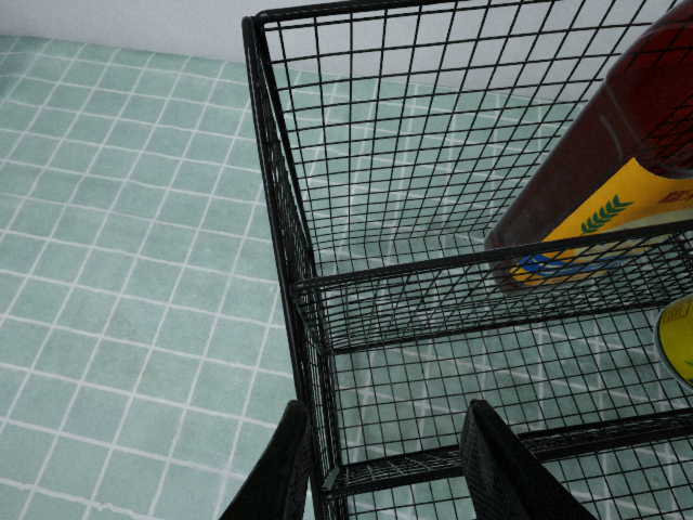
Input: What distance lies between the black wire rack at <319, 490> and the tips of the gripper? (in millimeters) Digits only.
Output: 55
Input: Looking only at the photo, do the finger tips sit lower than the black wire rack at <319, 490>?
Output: no
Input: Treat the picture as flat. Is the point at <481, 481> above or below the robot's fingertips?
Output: below
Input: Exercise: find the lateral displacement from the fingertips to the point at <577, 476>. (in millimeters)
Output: 164 to the right
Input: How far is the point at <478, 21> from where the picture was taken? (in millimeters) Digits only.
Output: 361
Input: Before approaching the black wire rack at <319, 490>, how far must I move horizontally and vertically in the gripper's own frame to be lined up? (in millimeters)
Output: 22 to the left / 49 down
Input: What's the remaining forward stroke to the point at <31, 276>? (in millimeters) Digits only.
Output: 228
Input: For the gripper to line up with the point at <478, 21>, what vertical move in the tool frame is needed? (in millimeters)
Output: 157 up
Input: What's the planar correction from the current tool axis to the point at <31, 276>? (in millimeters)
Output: 310 to the left / 65 down
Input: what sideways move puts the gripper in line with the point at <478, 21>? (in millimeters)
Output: 117 to the right
